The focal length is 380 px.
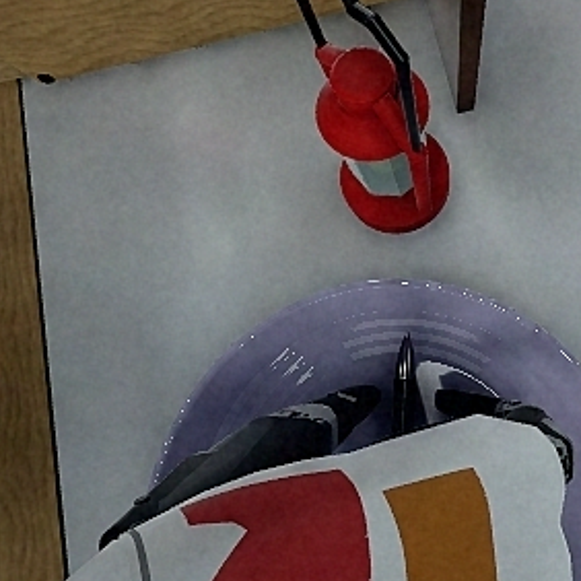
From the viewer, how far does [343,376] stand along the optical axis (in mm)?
189

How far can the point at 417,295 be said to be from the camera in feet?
0.514

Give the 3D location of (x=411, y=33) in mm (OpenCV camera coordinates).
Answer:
(73, -149, 202)

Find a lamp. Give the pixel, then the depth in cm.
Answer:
[373,87], 11.2 cm

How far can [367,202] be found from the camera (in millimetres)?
183

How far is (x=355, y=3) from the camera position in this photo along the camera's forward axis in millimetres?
83

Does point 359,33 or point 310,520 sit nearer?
point 310,520

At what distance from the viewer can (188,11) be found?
0.230 metres

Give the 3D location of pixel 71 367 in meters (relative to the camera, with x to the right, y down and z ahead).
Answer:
(-0.095, 0.038, 0.254)

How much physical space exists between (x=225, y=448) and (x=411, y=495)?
64 millimetres

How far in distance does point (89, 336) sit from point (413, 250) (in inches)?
6.82

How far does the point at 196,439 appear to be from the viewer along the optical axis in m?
0.192

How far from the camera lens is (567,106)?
159mm

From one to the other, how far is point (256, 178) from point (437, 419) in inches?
6.26

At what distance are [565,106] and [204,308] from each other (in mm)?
221

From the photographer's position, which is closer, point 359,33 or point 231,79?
point 359,33

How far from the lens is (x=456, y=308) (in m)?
0.151
